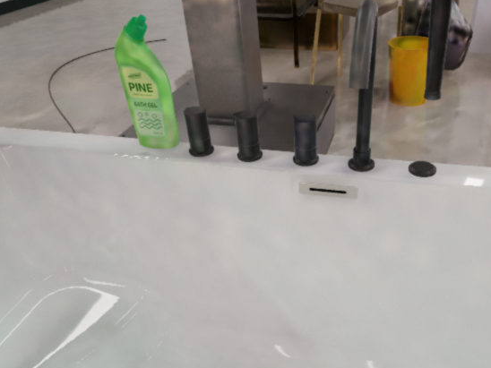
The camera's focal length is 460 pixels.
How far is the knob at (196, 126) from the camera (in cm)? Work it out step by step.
Actual span: about 8.1 cm
Endpoints: (193, 106), (202, 152)
Span in the image = sqrt((202 - 193)^2 + (152 - 106)^2) = 47 px
Distance from the camera = focal length * actual span / span in the image = 460 * 8.1 / 47 = 79.3 cm
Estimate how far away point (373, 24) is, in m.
0.53
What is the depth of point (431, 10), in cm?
63.0
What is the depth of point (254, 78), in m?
1.27
